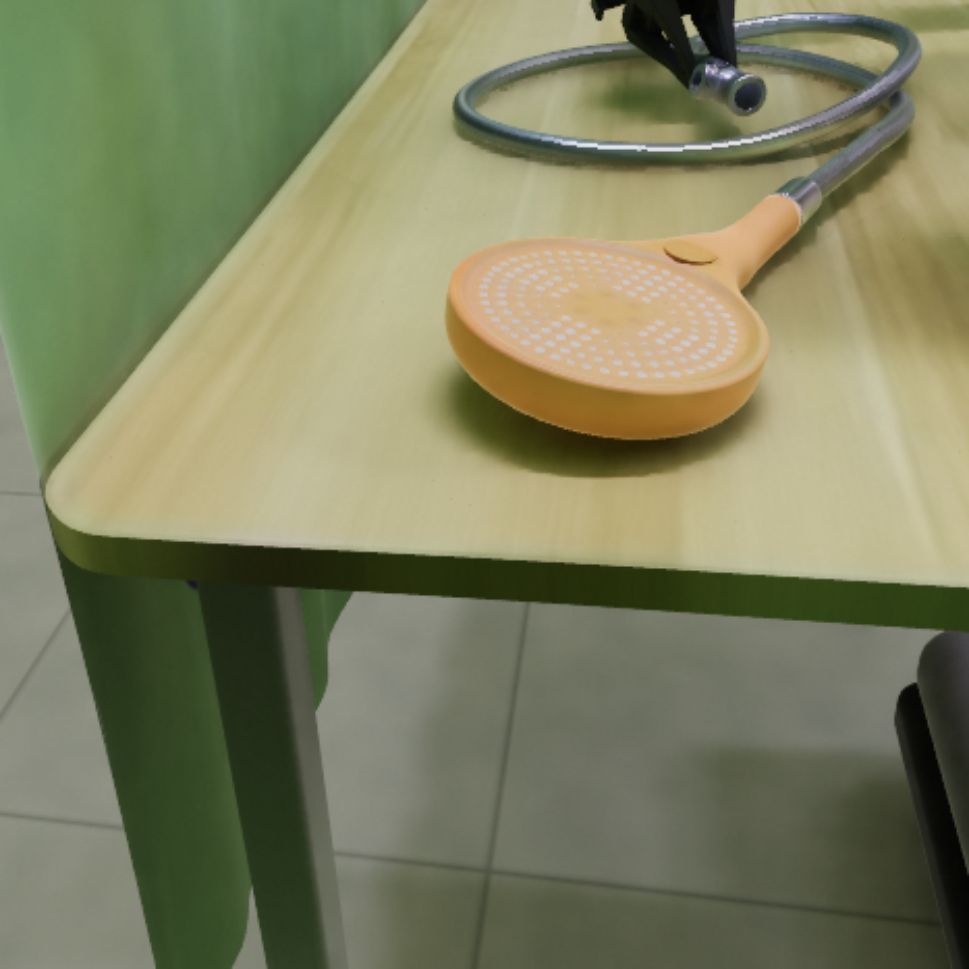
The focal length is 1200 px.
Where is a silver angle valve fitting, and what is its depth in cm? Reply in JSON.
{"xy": [750, 92], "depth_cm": 77.3}
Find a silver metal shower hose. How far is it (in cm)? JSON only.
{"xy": [608, 154], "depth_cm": 74.4}
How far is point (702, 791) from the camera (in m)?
1.26
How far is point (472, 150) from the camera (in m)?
0.80
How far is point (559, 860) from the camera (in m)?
1.19
